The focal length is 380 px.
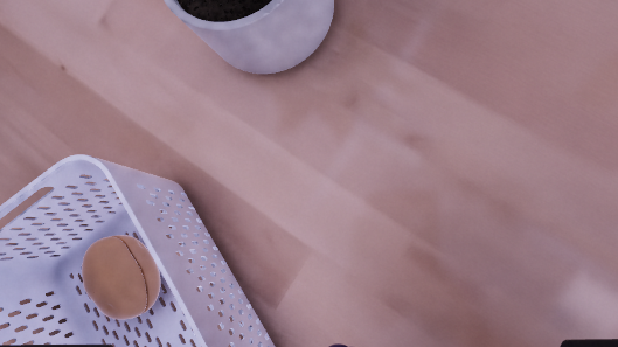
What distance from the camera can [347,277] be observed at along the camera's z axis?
25.2cm

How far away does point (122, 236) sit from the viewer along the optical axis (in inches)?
10.31

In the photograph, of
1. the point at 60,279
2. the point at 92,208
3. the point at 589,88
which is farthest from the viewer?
the point at 60,279

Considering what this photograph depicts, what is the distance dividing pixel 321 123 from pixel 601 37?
0.601 feet

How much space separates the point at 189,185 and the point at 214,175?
0.067 ft

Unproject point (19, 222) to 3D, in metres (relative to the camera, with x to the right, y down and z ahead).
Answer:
(-0.171, 0.028, 0.232)

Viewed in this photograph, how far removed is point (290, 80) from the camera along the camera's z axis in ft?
0.887

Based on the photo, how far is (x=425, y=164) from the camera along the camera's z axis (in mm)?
245

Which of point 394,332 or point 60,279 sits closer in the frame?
point 394,332

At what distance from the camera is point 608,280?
21.7 centimetres

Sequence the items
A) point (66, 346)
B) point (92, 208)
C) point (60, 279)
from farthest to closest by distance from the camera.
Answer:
point (60, 279)
point (92, 208)
point (66, 346)

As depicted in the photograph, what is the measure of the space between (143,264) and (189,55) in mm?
156

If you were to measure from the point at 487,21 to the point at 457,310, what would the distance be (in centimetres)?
18.6

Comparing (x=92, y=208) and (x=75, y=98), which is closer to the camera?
(x=92, y=208)

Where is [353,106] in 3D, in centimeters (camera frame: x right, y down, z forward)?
(3.1, -4.7, 25.8)

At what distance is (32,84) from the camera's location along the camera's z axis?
1.062ft

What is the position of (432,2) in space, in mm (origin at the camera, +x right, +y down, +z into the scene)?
(85, -117, 250)

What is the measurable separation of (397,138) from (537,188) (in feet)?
0.296

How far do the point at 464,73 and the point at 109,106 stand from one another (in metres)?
0.269

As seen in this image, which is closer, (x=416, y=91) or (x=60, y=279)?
(x=416, y=91)

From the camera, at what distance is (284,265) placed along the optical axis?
0.263 meters

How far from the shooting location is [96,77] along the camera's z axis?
0.309 meters

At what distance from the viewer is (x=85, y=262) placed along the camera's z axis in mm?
250
